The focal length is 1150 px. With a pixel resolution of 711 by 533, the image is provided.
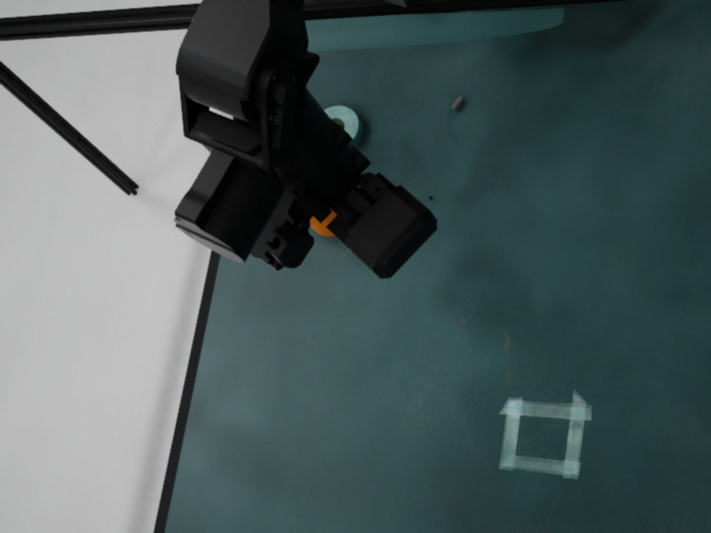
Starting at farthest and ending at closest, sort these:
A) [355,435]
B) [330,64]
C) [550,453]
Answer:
[330,64] > [355,435] > [550,453]

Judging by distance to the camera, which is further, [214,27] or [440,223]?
[440,223]

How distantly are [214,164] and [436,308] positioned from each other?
322mm

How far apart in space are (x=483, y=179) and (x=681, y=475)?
1.058 feet

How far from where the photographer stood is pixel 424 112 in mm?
1107

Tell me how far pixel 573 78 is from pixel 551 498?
1.287 feet

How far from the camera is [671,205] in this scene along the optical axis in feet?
3.239

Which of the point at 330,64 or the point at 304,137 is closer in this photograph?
the point at 304,137

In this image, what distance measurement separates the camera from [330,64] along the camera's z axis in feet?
3.829

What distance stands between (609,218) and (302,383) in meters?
0.310

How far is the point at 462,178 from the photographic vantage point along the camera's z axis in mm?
1065

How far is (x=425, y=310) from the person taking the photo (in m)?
1.026

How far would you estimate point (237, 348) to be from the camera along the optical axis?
1.074 metres

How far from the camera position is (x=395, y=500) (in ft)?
3.173

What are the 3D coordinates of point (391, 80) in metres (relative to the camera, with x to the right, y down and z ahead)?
(0.035, -0.185, 1.135)

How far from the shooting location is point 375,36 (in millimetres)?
1160

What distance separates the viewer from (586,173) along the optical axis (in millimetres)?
1026

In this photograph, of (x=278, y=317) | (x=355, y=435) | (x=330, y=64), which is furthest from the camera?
(x=330, y=64)

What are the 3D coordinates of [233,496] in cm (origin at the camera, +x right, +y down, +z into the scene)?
(-10.8, 20.4, 101.7)

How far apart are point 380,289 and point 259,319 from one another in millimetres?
120

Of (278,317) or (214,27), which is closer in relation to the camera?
(214,27)

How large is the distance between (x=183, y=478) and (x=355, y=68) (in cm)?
43.7

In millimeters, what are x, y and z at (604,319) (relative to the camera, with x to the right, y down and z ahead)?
(211, 45, 968)
